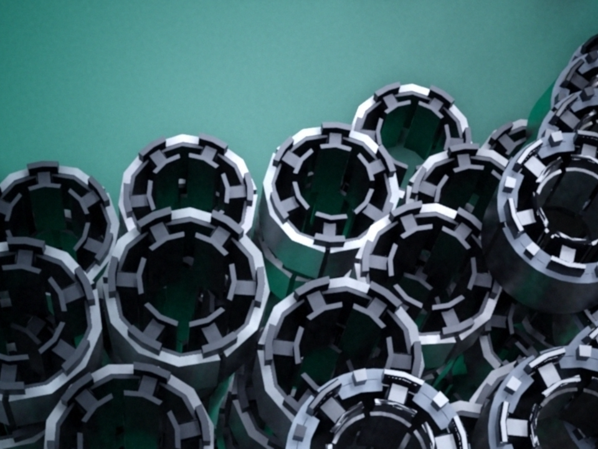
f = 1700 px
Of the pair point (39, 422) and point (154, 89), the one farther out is point (154, 89).
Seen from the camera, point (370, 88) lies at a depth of 54 centimetres.
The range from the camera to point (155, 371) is 37 centimetres.
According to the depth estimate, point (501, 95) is 54 centimetres from the camera.
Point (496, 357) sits 45 centimetres from the camera.
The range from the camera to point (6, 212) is 45 centimetres.
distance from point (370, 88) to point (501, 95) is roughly 4 centimetres
